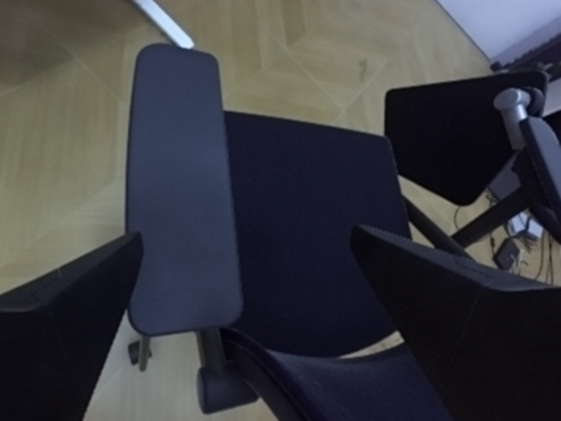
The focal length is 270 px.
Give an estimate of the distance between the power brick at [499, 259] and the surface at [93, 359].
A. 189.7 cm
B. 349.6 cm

A

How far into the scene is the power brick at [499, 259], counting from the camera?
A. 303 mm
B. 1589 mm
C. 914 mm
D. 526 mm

B

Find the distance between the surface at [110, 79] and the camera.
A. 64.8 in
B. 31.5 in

B

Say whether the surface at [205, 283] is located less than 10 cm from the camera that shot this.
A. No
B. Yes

A

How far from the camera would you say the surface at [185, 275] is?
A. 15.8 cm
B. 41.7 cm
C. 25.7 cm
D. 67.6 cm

A

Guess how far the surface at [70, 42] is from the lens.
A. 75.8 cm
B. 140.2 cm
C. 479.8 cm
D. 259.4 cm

A

